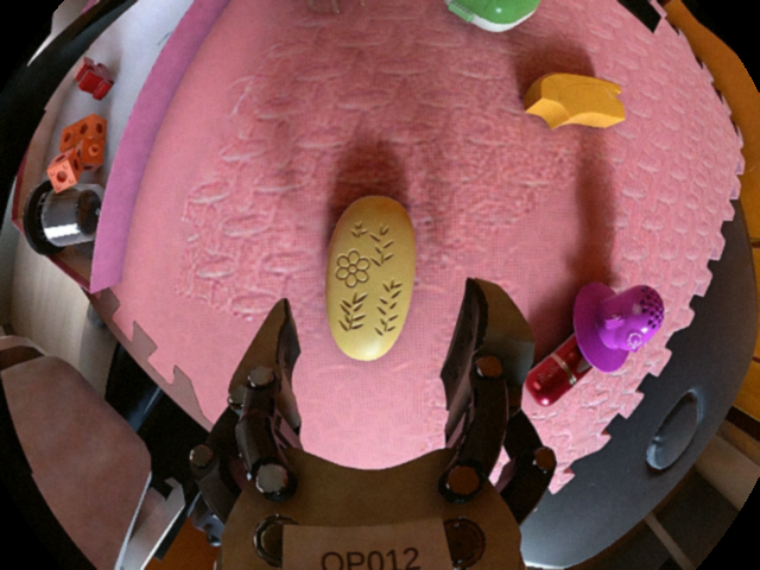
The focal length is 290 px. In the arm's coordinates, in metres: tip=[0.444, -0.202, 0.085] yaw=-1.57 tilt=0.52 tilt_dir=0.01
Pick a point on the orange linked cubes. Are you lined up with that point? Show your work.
Orange linked cubes: at (93, 151)
Going straight down, the gripper lands at: (374, 291)
Error right in the picture ≈ -0.198 m
Error up in the picture ≈ 0.105 m
Picture right, in the arm's axes = (cos(yaw), sin(yaw)) = (cos(-1.57), sin(-1.57)) = (0.001, -1.000)
Picture up, in the arm's axes = (-sin(yaw), cos(yaw)) = (1.000, 0.001)
Move = error right × picture right + error up × picture up = -0.198 × (0.001, -1.000) + 0.105 × (1.000, 0.001) = (0.105, 0.198) m
New position = tip + move = (0.444, -0.202) + (0.105, 0.198) = (0.549, -0.004) m
Distance to move = √(0.105² + 0.198²) = 0.224 m
Lined up (within 0.02 m)? 0.224 ≥ 0.02, so no
